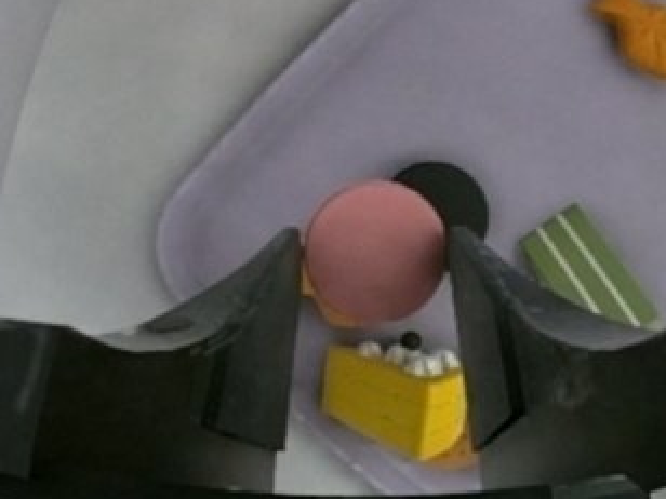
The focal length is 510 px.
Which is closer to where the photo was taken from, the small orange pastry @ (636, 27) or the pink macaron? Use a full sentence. Between the small orange pastry @ (636, 27) and the pink macaron, the lens is nearest to the pink macaron.
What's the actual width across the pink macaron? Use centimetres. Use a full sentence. The pink macaron is approximately 4.4cm in width.
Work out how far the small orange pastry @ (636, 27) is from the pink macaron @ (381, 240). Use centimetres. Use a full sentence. A string stretched from the small orange pastry @ (636, 27) to the pink macaron @ (381, 240) would measure 14.8cm.
